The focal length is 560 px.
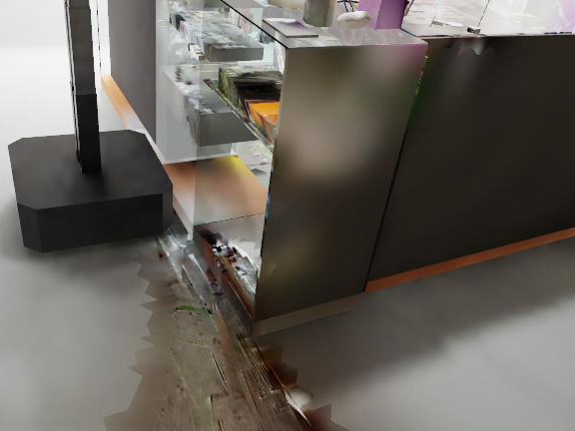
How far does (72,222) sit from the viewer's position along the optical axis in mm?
2230

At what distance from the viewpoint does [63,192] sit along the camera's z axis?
7.383 feet

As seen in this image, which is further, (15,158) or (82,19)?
(15,158)

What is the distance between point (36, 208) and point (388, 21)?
144.2 cm

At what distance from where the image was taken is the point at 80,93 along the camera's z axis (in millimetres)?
2196

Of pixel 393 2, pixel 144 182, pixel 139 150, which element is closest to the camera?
pixel 393 2

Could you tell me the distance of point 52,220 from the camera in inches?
86.11

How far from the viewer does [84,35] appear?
2.085 m

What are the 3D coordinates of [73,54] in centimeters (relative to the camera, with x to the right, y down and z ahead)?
(-79.8, -60.1, 210.5)

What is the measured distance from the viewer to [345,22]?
165.0 cm

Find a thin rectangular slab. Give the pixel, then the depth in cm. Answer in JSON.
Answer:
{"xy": [290, 26], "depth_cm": 160.5}

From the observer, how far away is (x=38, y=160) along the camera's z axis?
7.957ft

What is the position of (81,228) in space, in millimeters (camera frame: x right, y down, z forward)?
(-825, 54, 2262)

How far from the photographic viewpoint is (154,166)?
8.230ft

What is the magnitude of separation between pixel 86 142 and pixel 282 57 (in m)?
0.885

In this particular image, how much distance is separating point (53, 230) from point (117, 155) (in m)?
0.494

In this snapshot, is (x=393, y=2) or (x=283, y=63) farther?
(x=283, y=63)

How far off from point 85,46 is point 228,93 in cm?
60.8
